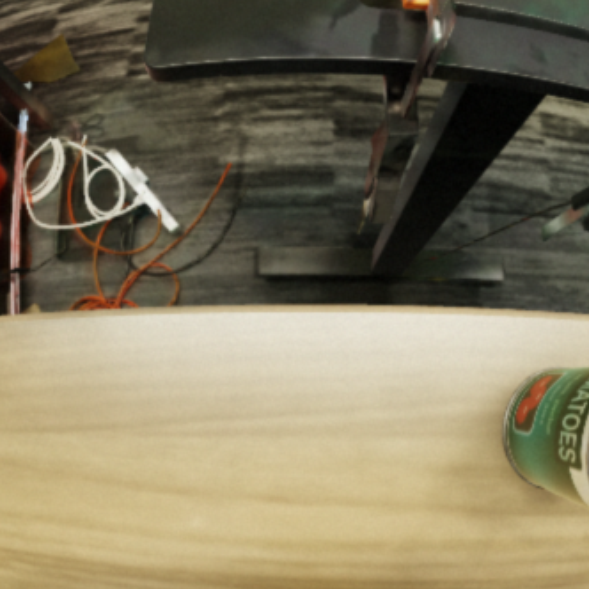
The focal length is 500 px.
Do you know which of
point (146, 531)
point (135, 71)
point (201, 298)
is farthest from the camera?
point (135, 71)

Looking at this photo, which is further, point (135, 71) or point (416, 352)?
point (135, 71)

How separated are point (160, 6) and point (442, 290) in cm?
107.1

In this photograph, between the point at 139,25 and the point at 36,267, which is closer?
the point at 36,267

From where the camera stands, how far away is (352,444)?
161 mm

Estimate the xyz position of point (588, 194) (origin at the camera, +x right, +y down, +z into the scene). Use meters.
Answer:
(0.293, -0.114, 0.448)

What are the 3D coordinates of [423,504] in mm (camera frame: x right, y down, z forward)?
(44, 71, 156)

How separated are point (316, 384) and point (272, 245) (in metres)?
1.126

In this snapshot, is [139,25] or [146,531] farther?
[139,25]

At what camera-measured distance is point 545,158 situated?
1305mm

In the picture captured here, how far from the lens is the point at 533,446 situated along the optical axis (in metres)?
0.134

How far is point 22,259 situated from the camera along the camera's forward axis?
1247 mm

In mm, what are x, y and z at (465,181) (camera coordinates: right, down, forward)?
(221, -154, 629)

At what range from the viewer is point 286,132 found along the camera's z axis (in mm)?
1334

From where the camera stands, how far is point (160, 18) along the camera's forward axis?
29.3cm

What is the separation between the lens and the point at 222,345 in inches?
6.62

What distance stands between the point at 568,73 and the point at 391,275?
3.031 feet

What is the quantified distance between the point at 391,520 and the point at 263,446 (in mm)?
51

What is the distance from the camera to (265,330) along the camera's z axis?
0.552 ft

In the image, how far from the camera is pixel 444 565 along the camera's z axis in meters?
0.152

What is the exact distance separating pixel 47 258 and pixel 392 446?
4.461 feet

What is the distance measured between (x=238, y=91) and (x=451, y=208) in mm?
870

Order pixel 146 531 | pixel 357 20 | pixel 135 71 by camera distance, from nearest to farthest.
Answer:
pixel 146 531, pixel 357 20, pixel 135 71
